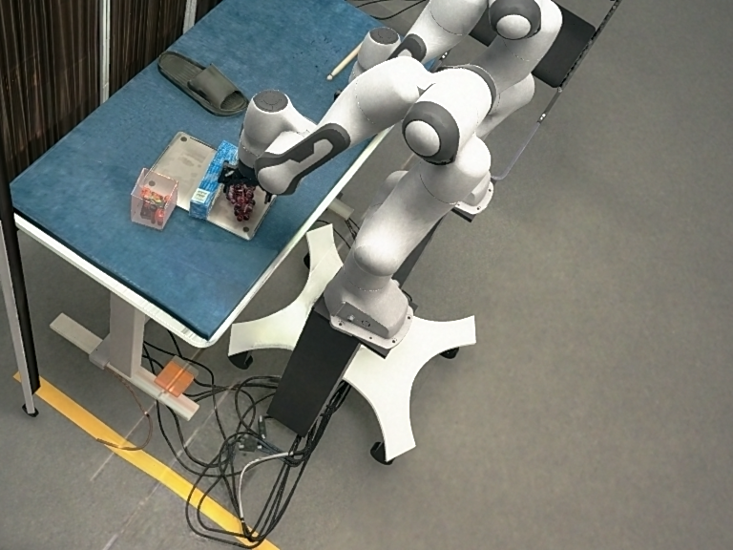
closer to camera: the dark olive-grey slipper at (215,97) or the transparent pinkish box at (148,189)? Return JSON.
Answer:
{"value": "transparent pinkish box"}
closer to camera: the spot at (179,235) or the spot at (365,148)? Return JSON.
Answer:
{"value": "spot at (179,235)"}
closer to camera: the spot at (248,261) or the spot at (327,415)? Return JSON.
Answer:
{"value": "spot at (248,261)"}
closer to camera: the spot at (359,131) or the spot at (238,251)? Return JSON.
Answer:
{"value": "spot at (359,131)"}
Roughly how far is the transparent pinkish box at (148,189) from the dark olive-grey slipper at (215,97) in the actual scene, in meters? No need to be exact. Return JSON.
Answer:
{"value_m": 0.4}
Let me know the depth of the spot at (28,340). Use meters. No need to be exact. Return JSON.
Answer:
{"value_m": 2.1}
What is the Euclidean distance between the spot at (28,340) and the spot at (327,415), in meters? No need to be exact. Return JSON.
Answer:
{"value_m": 0.9}
